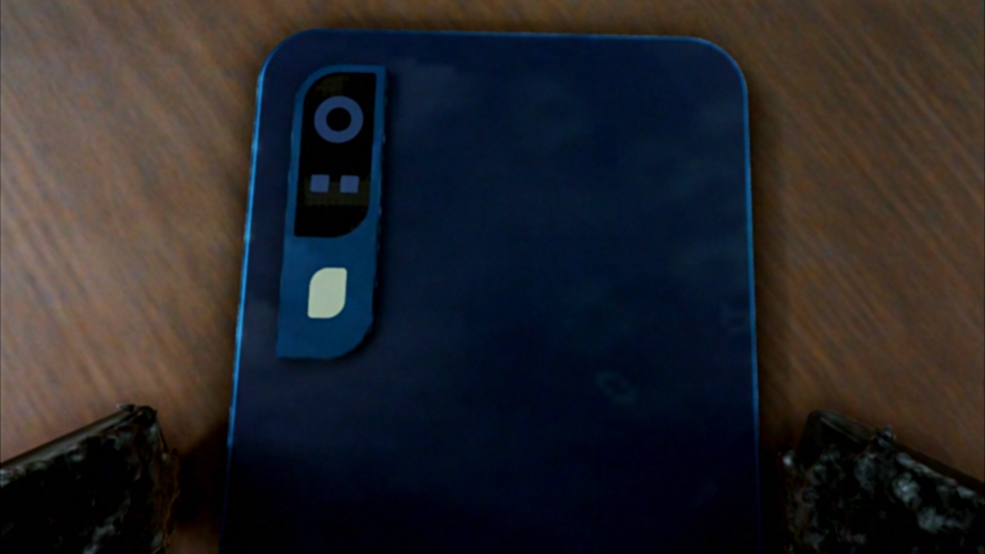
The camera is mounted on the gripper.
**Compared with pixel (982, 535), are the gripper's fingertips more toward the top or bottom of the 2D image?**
The gripper's fingertips are closer to the top edge than pixel (982, 535).

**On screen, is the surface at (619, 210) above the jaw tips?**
Yes.

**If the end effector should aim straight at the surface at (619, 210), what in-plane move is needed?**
Needs 21 mm to the right and 29 mm up to point at the surface at (619, 210).

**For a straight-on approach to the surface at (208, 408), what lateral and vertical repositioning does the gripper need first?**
I'd say 43 mm to the left and 1 mm up.

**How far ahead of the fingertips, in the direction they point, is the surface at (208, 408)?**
About 7 mm.

